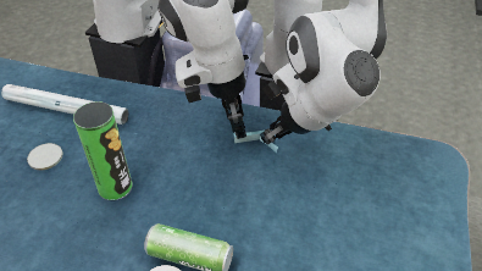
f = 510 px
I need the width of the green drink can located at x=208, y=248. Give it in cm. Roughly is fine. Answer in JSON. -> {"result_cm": 5}
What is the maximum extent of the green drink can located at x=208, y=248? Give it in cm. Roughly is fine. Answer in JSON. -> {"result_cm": 15}
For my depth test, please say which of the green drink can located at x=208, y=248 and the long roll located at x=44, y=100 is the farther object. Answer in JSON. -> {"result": "long roll"}
